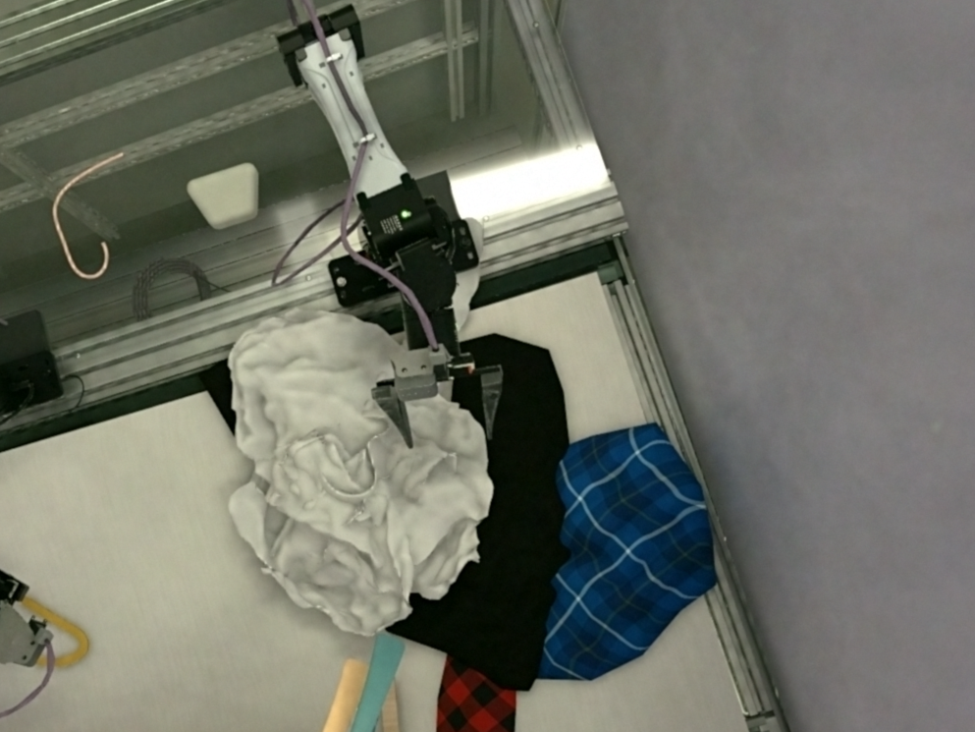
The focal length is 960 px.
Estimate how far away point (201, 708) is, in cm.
130.0
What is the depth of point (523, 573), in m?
1.220
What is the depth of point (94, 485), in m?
1.352
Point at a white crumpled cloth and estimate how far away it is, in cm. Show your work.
Location: (298, 393)
Opposite edges: (240, 335), (446, 592)
Apparent size = √((446 - 240)² + (592 - 335)²) = 329 px
True size ≈ 42.7 cm
Depth = focal length · true size / apparent size = 960 · 42.7 / 329 = 124.6 cm
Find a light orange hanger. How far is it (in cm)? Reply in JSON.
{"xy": [346, 703], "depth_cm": 87.2}
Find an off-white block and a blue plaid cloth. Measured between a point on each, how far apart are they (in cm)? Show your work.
Off-white block: at (215, 191), depth ≈ 132.9 cm
Blue plaid cloth: at (652, 560), depth ≈ 121.4 cm
Difference across the image ≈ 75.6 cm
Depth difference = 132.9 - 121.4 = 11.5 cm
Distance = √(difference across the image² + depth difference²) = √(75.6² + 11.5²) = 76.5 cm
